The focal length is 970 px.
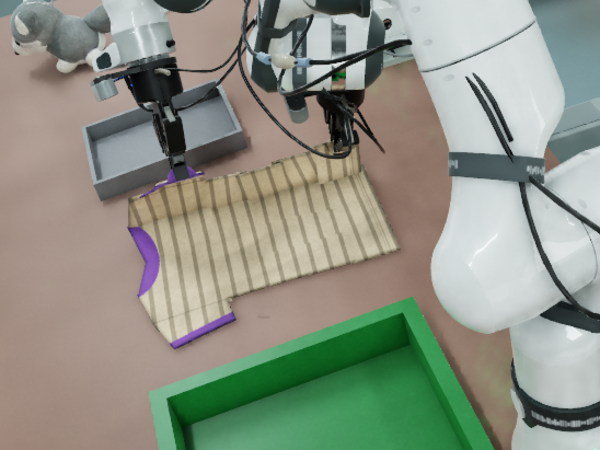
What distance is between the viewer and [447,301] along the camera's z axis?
2.857 ft

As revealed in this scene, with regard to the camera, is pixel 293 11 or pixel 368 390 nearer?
pixel 293 11

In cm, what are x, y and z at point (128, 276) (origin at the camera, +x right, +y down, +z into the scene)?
(-27.8, 8.4, 157.4)

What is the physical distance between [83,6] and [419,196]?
122.8 cm

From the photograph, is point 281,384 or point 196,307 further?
point 196,307

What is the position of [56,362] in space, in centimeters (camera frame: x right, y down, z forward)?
(-36.7, 20.8, 146.0)

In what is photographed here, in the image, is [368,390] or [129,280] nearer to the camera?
[368,390]

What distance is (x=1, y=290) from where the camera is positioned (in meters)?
1.624

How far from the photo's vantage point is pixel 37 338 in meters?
1.511

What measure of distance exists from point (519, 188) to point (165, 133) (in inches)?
28.55

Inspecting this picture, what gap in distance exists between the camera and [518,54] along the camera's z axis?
0.818 metres

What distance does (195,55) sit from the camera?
6.840ft

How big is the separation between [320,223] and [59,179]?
22.59 inches

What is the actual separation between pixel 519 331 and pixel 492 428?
0.845 feet

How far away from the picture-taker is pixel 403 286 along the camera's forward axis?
141.1cm

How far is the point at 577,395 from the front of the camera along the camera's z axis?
3.205 ft

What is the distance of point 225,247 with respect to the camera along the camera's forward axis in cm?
156.3
